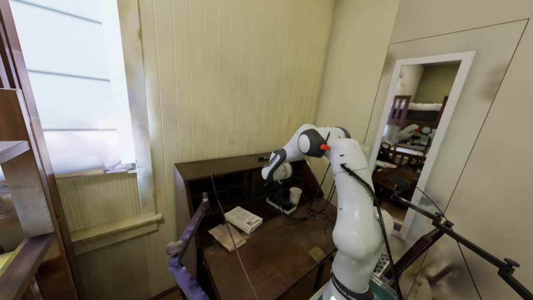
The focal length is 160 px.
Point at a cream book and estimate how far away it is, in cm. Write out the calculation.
Pixel: (253, 221)
Opposite edges: (230, 210), (257, 227)
Apparent span = sqrt((257 - 230)^2 + (227 - 210)^2) = 32 px
Actual span ≈ 20.1 cm
Depth = focal length * actual span / apparent span = 160 * 20.1 / 32 = 100.5 cm
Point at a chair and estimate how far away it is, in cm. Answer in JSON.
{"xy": [421, 246], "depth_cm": 79.2}
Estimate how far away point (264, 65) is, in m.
1.304
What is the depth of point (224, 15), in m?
1.037
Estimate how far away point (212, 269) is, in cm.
69.9
